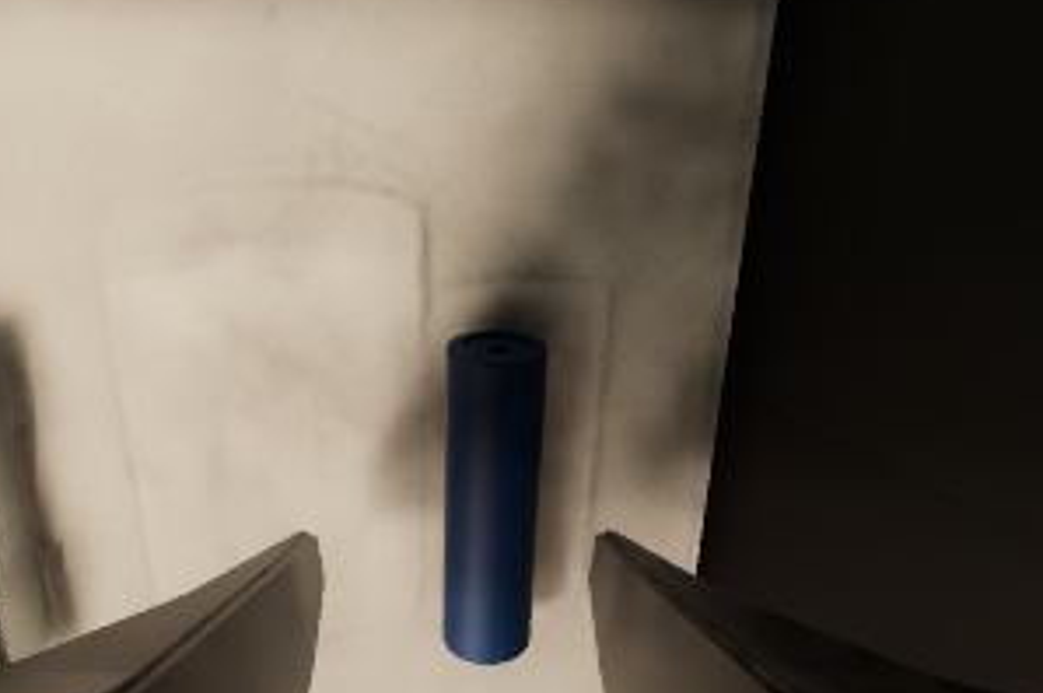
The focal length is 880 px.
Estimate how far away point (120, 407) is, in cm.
13.4
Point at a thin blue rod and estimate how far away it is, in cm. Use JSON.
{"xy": [488, 372], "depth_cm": 11.6}
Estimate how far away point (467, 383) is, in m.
0.12
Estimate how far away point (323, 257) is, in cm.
12.4
